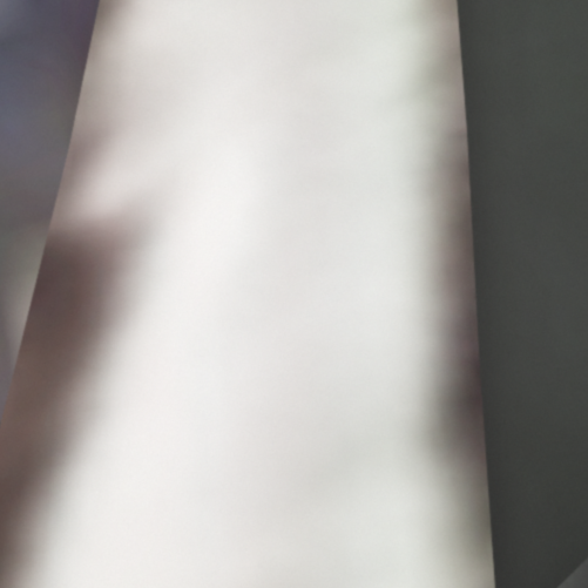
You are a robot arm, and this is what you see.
Input: The point at (558,82) — depth?
Options: 131 mm | 71 mm
Output: 131 mm
Input: How far would I have to move to get from the point at (12,282) to the point at (277,458) in a straight line?
Options: 274 mm | 68 mm | 136 mm
Output: 136 mm
Input: depth from camera for the point at (431,144)
Options: 111 mm | 54 mm
Output: 111 mm
Input: Which is nearest the camera out of the point at (277,458) and the point at (12,282)?
Options: the point at (277,458) | the point at (12,282)
Output: the point at (277,458)
Input: Report the depth value at the point at (382,139).
Options: 57 mm | 112 mm
Output: 112 mm
Input: Which one's nearer, the point at (44,100) or the point at (400,248)?
Options: the point at (400,248) | the point at (44,100)
Output: the point at (400,248)
